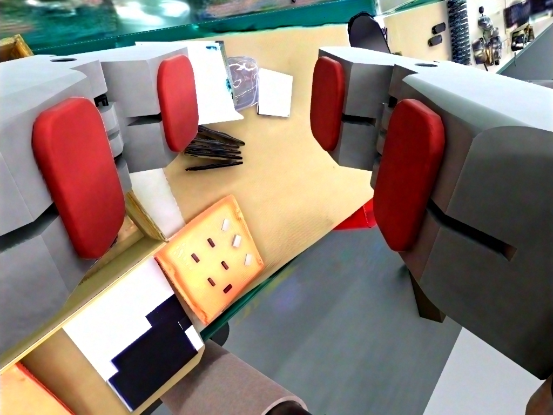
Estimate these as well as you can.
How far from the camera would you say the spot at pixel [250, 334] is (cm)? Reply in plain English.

It's 154.3 centimetres away.

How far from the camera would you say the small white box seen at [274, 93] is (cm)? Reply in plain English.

It's 58.2 centimetres away.

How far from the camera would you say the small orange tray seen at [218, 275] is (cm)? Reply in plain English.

It's 49.9 centimetres away.

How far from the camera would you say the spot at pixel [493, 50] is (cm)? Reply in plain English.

It's 150.1 centimetres away.

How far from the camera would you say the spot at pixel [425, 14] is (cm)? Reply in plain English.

It's 101.5 centimetres away.

